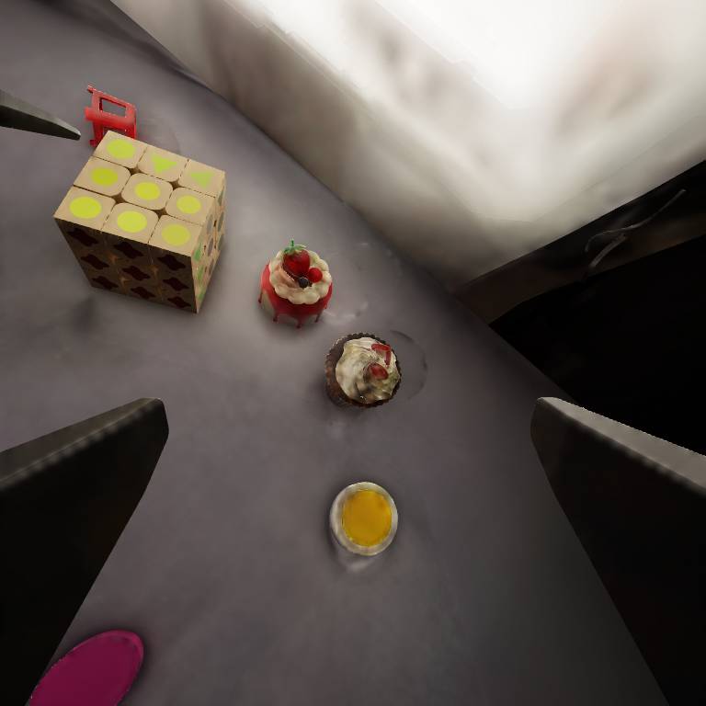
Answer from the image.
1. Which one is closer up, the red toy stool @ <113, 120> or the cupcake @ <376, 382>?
cupcake
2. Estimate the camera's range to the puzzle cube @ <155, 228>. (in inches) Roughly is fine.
11
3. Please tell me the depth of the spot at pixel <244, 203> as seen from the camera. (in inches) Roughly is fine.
16
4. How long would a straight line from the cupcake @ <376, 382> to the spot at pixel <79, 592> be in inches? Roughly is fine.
10
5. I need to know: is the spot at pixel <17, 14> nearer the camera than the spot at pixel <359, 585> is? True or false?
false
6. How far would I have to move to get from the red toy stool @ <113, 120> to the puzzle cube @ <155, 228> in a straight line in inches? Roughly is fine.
7
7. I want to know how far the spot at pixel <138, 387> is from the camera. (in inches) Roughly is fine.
12
